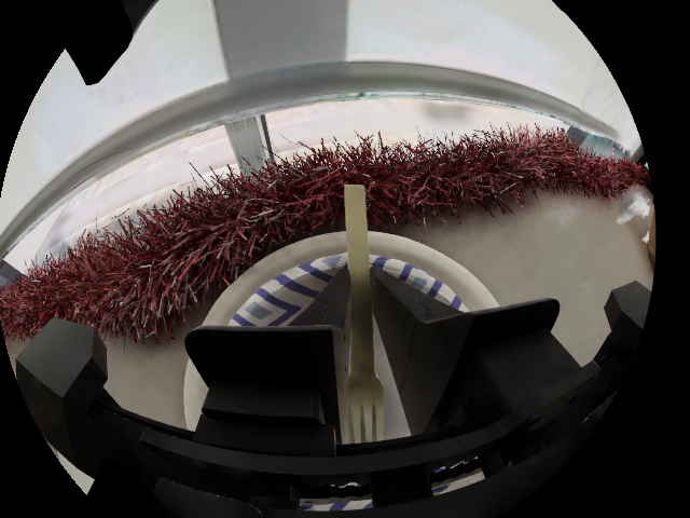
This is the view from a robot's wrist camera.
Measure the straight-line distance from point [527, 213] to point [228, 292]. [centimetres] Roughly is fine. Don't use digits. Twenty-nine centimetres.
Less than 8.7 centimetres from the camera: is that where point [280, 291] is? No.
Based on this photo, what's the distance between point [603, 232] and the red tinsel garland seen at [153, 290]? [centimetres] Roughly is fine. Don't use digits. Fifty-two centimetres.
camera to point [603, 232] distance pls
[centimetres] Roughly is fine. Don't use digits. Twenty-one centimetres.
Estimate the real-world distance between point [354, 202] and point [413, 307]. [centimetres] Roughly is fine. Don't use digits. Six centimetres.
